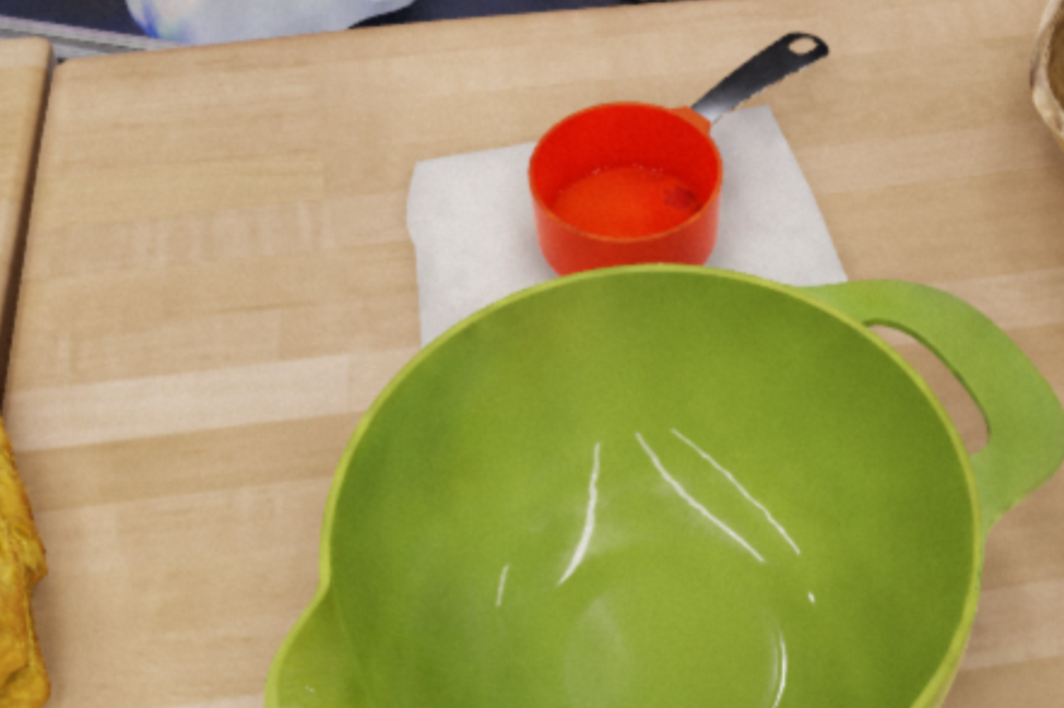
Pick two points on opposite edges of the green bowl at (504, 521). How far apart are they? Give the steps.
Real size ≈ 20.4 cm
Edge pixels: (327, 496), (1032, 496)
Size in pixels = 1032 - 327 = 705 px
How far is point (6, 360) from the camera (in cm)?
67.0
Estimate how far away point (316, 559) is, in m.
0.60
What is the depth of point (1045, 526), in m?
0.62
